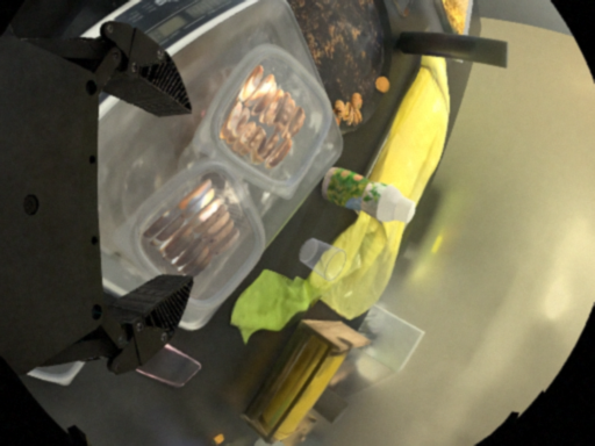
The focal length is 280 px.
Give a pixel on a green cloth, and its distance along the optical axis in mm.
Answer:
(285,297), 599 mm

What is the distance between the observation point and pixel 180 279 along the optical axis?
0.163m

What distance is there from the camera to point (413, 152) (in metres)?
0.803

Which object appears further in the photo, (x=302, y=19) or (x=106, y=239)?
(x=302, y=19)

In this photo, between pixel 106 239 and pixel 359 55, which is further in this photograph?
pixel 359 55

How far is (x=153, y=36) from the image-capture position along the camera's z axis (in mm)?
205

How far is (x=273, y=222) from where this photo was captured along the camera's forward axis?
1.182ft

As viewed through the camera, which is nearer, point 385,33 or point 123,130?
point 123,130

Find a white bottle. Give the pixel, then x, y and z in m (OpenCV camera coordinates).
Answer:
[359, 187], at (0.123, -0.070, 0.533)

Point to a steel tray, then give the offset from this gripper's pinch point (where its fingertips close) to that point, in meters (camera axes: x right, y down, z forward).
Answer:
(385, 137), offset (0.316, -0.210, 0.504)

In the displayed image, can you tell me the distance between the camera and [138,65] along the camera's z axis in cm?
9.7

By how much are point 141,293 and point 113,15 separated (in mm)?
293

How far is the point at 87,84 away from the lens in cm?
6.0

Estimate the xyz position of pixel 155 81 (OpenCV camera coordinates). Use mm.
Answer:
(-72, -71, 113)

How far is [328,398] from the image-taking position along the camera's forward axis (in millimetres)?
928

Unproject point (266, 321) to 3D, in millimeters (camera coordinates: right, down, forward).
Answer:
(-71, 226, 604)

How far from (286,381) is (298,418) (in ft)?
0.444

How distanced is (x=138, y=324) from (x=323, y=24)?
0.537 metres

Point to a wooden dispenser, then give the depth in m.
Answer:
[344,337], 0.775 m

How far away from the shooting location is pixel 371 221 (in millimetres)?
761

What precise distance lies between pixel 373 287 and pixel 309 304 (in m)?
0.448

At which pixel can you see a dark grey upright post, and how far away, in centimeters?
(489,52), 46.1 centimeters
